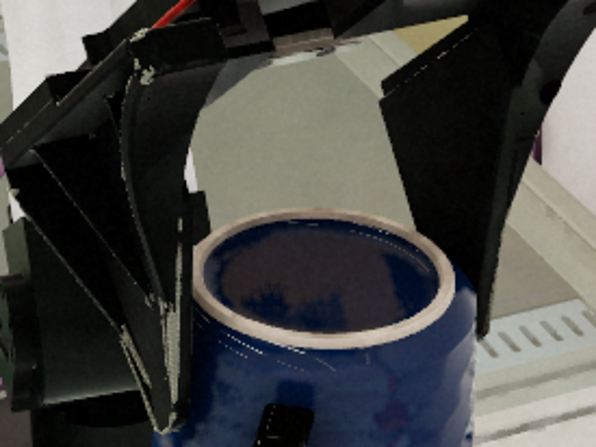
Quick check: how far is the dark blue mug located at 378,333 from pixel 27,443? Measure in cm. 40.9
the dark blue mug located at 378,333 further than 20 cm from cam Yes.
Does pixel 503,1 sit beyond the 40 cm mark from the camera? Yes.
What margin of depth does pixel 27,443 have over pixel 402,435? Measure in cm. 37.3
Can you tell me which is farther away, pixel 87,378 or pixel 107,33? pixel 87,378
